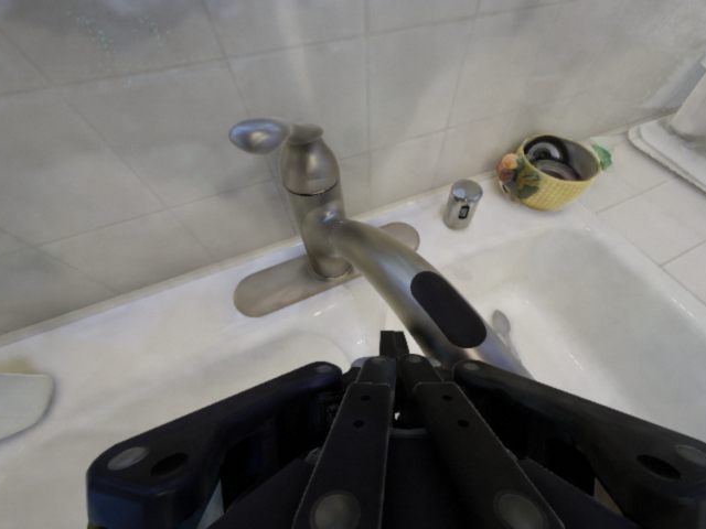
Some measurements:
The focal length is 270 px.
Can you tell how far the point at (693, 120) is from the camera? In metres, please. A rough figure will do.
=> 0.43 meters
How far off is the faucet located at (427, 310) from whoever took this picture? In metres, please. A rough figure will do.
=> 0.12 meters
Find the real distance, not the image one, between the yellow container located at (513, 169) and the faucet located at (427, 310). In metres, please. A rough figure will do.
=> 0.37 meters
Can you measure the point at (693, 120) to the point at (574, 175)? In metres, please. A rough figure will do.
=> 0.33 meters
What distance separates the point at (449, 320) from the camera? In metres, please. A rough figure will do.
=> 0.11 meters
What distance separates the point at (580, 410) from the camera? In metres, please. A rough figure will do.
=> 0.06 meters
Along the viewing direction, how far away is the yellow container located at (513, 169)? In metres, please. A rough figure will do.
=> 0.38 meters
